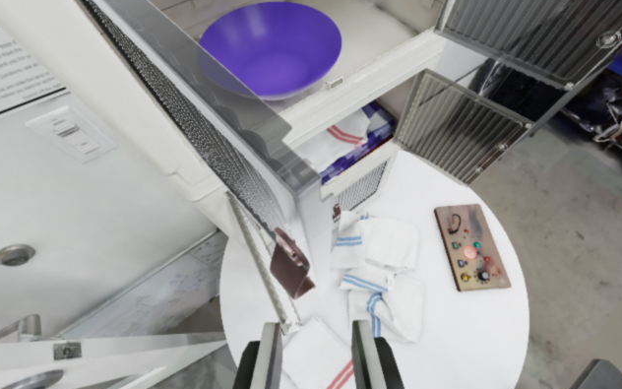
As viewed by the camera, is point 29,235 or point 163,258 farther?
point 163,258

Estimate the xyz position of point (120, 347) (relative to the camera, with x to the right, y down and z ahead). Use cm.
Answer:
(-44.2, 35.5, 62.9)

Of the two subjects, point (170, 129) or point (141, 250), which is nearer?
point (170, 129)

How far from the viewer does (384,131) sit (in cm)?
62.6

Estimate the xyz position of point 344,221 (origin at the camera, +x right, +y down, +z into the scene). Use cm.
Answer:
(10.5, 7.9, 78.3)

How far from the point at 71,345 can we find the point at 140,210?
32.6cm

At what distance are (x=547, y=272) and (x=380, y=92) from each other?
1738 millimetres

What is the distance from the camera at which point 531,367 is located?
1266 mm

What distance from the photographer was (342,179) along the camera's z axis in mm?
581

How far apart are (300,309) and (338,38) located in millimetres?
679

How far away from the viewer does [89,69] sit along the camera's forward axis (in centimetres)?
16.6

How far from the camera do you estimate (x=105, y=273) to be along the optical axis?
84.3cm

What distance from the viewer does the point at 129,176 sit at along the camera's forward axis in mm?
631

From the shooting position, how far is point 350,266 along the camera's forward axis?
0.758 m

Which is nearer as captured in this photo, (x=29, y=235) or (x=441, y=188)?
(x=29, y=235)

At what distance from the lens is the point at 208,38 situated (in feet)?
1.249

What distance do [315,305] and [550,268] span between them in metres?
1.540
